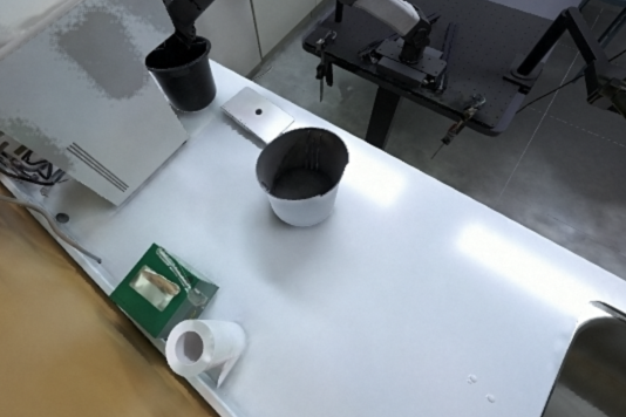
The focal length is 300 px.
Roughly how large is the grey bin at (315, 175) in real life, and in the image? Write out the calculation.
True size ≈ 20.0 cm
Edges: (282, 220), (314, 126)
Apparent size = sqrt((314 - 282)^2 + (220 - 126)^2) = 99 px
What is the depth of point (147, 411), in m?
0.39
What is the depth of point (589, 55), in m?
0.64
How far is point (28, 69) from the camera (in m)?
0.42
